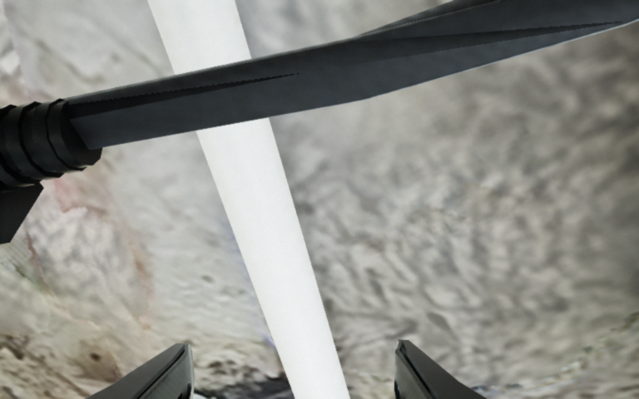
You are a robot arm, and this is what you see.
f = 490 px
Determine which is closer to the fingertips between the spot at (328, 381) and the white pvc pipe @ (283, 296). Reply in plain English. Of the spot at (328, 381) and the white pvc pipe @ (283, 296), the fingers are closer to the white pvc pipe @ (283, 296).
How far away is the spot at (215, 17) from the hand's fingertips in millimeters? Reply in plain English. Distance from the fingertips to the spot at (215, 17): 117 mm.
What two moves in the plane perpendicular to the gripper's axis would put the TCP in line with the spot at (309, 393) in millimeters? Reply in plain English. To line the gripper up with the spot at (309, 393), it should move 2 mm right and 86 mm down.
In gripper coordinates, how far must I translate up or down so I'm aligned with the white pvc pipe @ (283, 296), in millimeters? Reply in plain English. The up/down move of the end effector in its own frame that lines it up with the white pvc pipe @ (283, 296) is 22 mm down.
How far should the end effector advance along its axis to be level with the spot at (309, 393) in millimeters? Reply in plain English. The forward offset of the spot at (309, 393) from the gripper's fingertips along the approach axis is 84 mm.
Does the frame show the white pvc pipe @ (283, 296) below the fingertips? No.
